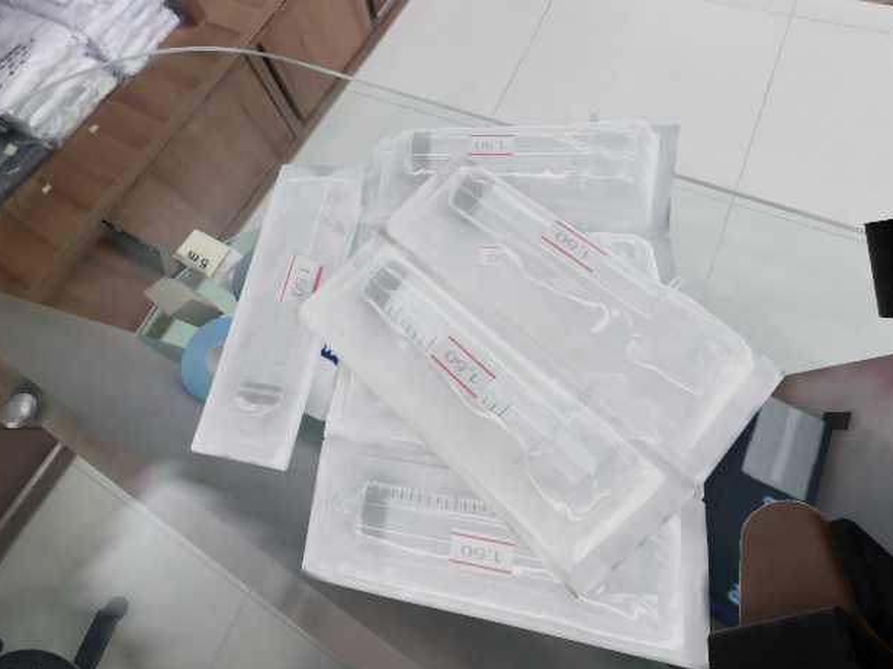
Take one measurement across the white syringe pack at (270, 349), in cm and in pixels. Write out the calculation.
Actual span ≈ 14.7 cm
Opposite edges: (238, 461), (323, 165)
Span in pixels = √((323 - 238)² + (461 - 165)²) = 308 px
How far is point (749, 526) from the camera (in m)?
0.088
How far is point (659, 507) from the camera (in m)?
0.141
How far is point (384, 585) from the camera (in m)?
0.166
